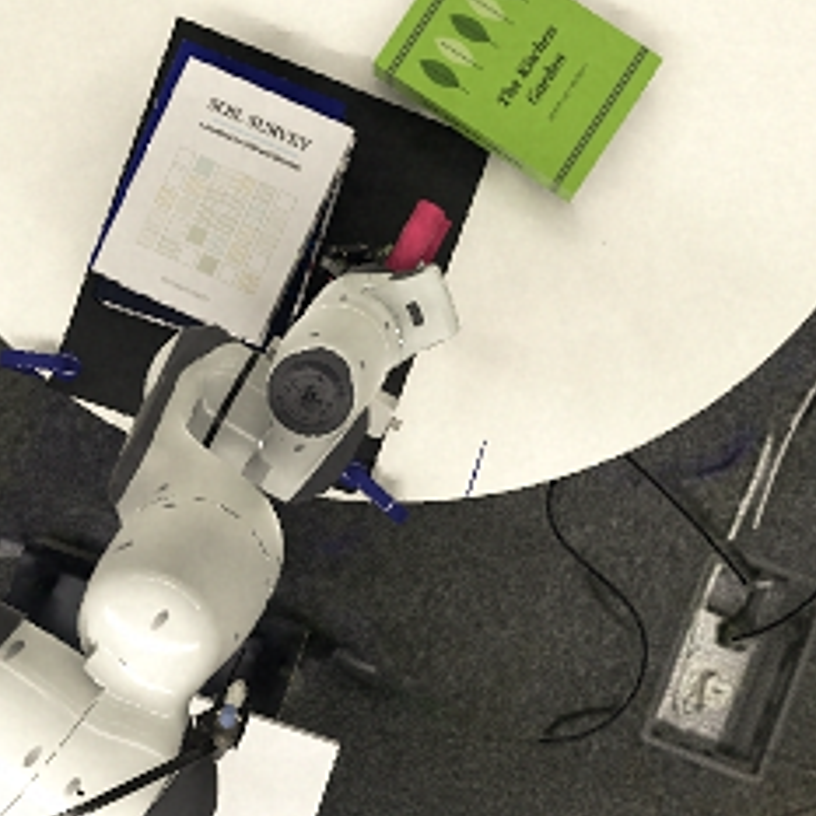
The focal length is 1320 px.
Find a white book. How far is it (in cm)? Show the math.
Location: (208, 260)
Edges: (175, 309), (273, 94)
Size in the image = √((273 − 175)² + (309 − 94)²) = 236 px
Physical size ≈ 23.6 cm
Distance = focal length × physical size / size in the image = 1320 × 23.6 / 236 = 132.0 cm
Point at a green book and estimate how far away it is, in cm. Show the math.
Location: (520, 89)
Edges: (416, 0), (616, 131)
Size in the image = √((616 − 416)² + (131 − 0)²) = 239 px
Physical size ≈ 25.3 cm
Distance = focal length × physical size / size in the image = 1320 × 25.3 / 239 = 139.7 cm
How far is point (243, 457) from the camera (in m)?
1.092
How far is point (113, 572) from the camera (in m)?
0.800
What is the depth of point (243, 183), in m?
1.310
